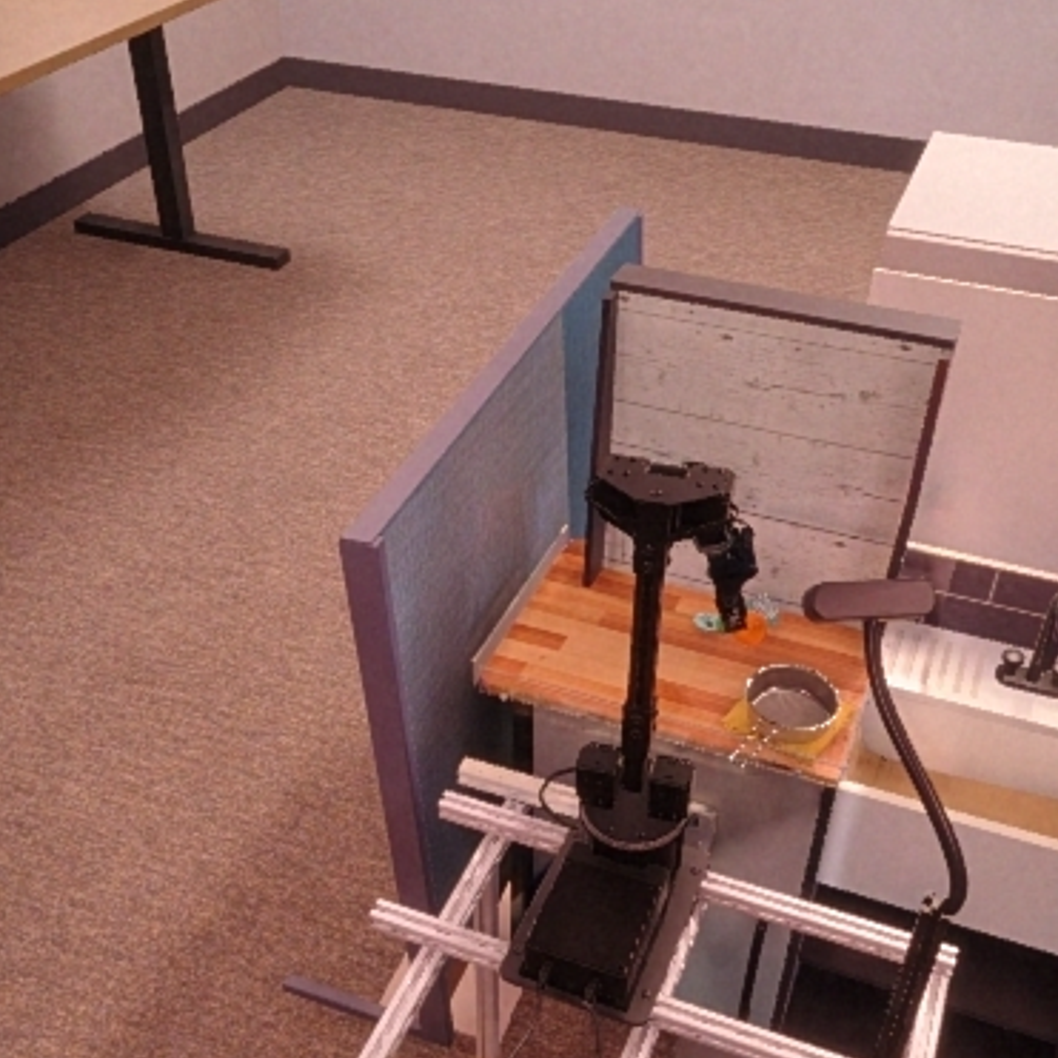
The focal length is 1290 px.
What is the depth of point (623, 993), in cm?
104.5
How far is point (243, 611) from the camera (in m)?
2.308
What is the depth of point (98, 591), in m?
2.352
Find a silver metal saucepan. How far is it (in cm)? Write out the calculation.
Pixel: (799, 697)
Edge pixels: (747, 704), (841, 704)
Size in the image = 841 - 747 = 94 px
Physical size: about 9.4 cm
Depth = focal length * physical size / size in the image = 1290 * 9.4 / 94 = 129.0 cm
